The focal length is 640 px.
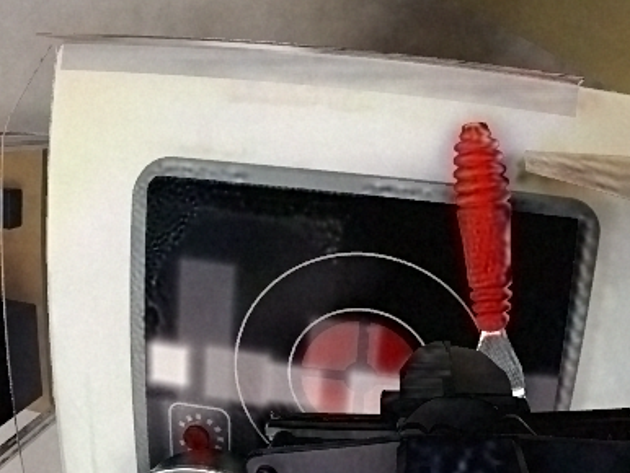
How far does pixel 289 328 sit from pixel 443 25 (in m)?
0.730

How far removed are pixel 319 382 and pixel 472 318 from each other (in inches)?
2.77

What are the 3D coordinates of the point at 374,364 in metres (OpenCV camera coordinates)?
(0.024, 0.053, 0.262)

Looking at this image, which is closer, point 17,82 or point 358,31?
point 358,31

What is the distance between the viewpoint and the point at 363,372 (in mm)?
263

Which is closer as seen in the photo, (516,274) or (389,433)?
(389,433)

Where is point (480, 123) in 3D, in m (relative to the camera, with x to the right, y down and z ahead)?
(0.062, -0.043, 0.234)

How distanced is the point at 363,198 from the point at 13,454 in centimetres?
83.4

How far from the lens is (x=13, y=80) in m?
1.008

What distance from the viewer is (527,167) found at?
0.237m

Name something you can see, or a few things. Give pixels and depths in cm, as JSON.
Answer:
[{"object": "red fork", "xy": [482, 183], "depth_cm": 22.9}]

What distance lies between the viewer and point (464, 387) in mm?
159

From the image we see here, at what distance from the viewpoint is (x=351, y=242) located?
255 millimetres

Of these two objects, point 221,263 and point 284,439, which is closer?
point 284,439

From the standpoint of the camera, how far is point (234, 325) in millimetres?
269

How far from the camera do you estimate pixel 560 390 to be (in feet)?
0.821

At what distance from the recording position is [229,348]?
0.890 ft

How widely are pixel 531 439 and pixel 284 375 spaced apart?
0.148 metres
